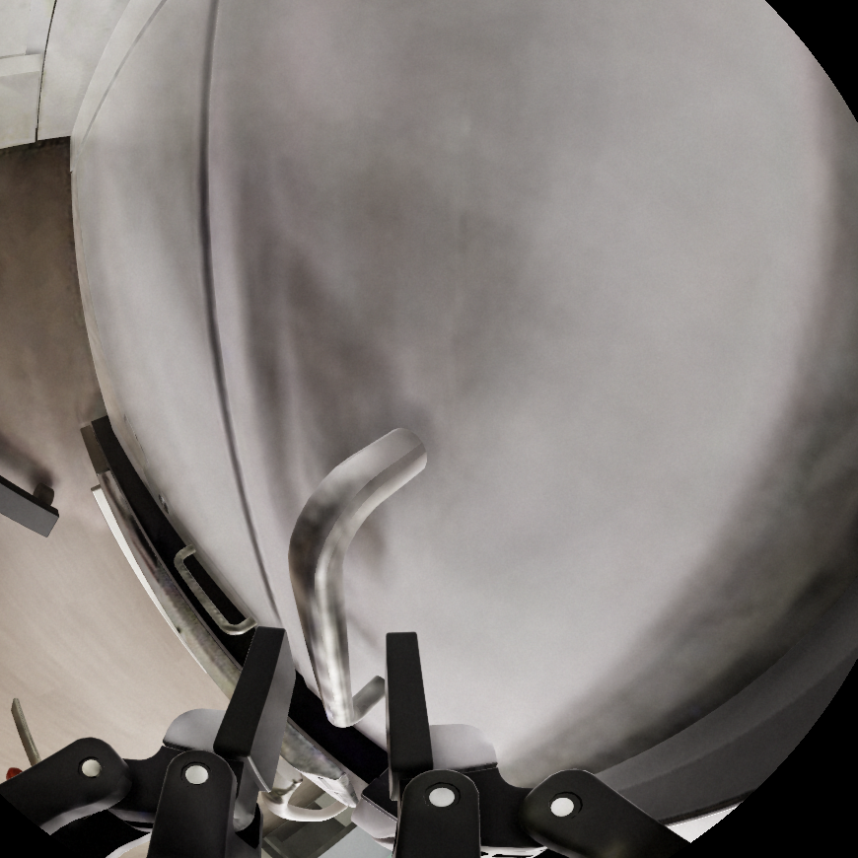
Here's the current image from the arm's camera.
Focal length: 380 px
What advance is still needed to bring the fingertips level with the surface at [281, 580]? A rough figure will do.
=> 7 cm
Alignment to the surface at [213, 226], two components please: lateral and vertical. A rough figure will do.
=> 4 cm left and 11 cm up
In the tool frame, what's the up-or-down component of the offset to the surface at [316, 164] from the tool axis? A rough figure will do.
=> 11 cm up
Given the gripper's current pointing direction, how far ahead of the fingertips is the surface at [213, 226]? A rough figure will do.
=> 4 cm
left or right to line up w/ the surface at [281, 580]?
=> left
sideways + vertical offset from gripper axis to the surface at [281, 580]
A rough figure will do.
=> 3 cm left and 3 cm down
